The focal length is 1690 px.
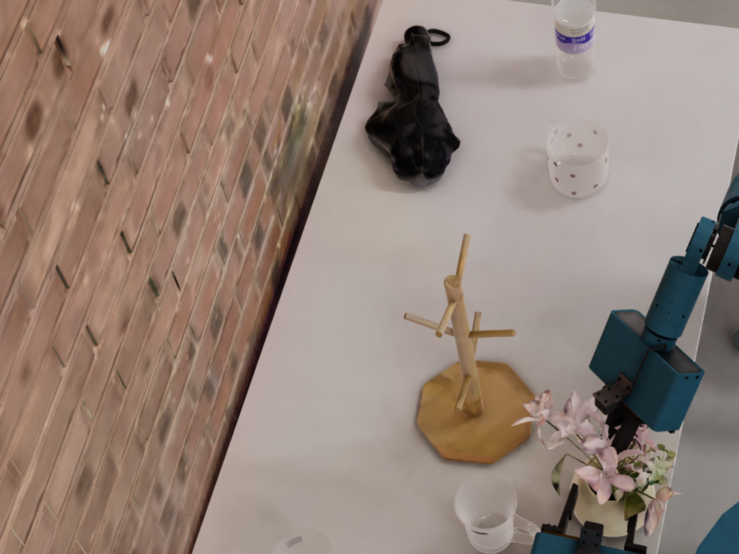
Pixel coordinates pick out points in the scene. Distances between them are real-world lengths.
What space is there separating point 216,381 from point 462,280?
0.401 m

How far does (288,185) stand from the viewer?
2.531 meters

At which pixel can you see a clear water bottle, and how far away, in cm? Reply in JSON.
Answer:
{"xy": [582, 48], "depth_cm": 256.8}

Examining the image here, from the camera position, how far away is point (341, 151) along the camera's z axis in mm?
2624

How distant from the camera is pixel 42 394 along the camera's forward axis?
69.39 inches

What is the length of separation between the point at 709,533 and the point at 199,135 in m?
1.106

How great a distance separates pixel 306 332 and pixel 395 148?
1.051 feet

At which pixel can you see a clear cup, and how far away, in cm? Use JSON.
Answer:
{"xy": [574, 165], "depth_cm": 254.7}

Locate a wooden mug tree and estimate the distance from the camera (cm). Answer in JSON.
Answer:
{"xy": [475, 393], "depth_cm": 228.3}

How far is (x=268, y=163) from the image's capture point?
2422 millimetres

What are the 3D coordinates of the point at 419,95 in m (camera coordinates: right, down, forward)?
(0.077, -0.278, 2.592)

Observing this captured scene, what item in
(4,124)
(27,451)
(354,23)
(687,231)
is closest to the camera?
(4,124)

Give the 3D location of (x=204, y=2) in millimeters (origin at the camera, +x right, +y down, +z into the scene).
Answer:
(-203, -338, 2083)

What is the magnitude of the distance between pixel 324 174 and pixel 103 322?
0.772 metres

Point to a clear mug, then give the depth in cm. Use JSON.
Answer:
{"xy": [478, 493], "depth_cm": 220.7}

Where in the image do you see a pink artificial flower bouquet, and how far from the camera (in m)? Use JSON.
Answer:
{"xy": [613, 478], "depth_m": 2.092}

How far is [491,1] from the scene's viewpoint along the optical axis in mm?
2747

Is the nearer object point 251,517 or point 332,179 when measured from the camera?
point 251,517

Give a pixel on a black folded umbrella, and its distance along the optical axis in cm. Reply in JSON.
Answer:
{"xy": [410, 110], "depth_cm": 255.6}

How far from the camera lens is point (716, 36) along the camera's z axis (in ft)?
8.690

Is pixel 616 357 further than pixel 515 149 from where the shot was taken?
No

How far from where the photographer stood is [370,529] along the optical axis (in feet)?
7.467

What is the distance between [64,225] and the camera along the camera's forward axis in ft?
5.773
